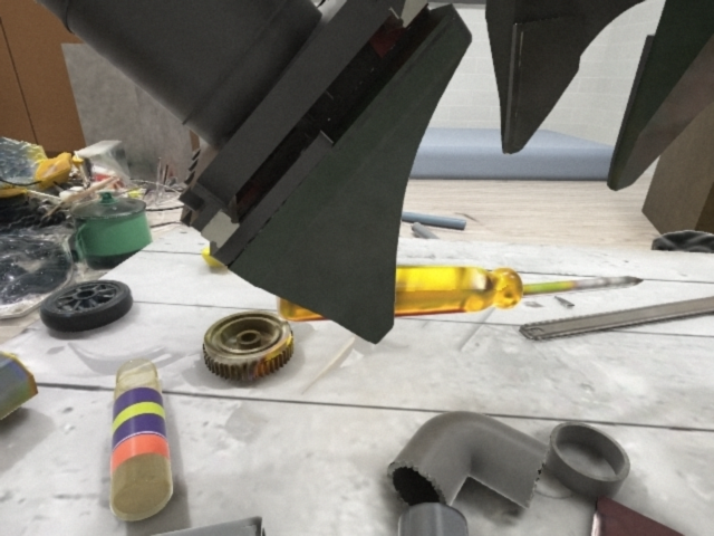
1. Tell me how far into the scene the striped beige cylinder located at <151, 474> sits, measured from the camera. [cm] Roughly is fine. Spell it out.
sixteen centimetres
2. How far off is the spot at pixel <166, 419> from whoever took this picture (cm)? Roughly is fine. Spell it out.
twenty-two centimetres
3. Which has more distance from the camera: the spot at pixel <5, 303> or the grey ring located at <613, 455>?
the spot at pixel <5, 303>
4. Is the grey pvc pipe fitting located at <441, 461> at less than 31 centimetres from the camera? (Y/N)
Y
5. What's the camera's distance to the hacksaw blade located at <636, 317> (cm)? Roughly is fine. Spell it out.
thirty-two centimetres
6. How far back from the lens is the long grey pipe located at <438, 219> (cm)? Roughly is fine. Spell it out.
one hundred forty-three centimetres
